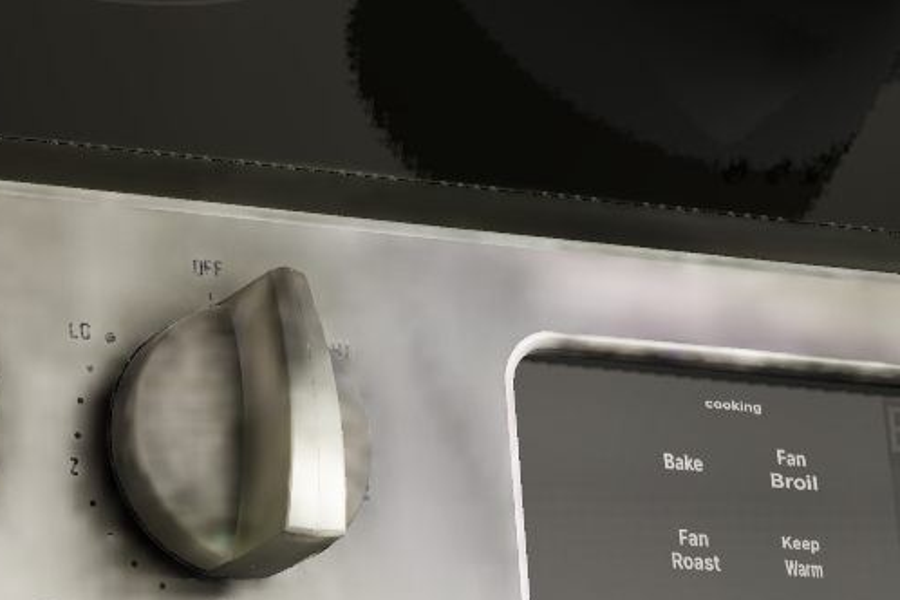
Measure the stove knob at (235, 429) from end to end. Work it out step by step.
True size ≈ 5.1 cm
Edge pixels: (185, 318), (297, 563)
Apparent size = sqrt((297 - 185)^2 + (563 - 318)^2) = 269 px
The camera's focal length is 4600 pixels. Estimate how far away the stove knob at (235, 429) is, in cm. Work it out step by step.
Depth = focal length * true size / apparent size = 4600 * 5.1 / 269 = 87.2 cm
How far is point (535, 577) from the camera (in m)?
0.91
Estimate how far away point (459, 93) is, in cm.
95.8
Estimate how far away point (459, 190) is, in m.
0.93
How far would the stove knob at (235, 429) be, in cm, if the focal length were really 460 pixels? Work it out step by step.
Depth = focal length * true size / apparent size = 460 * 5.1 / 269 = 8.7 cm
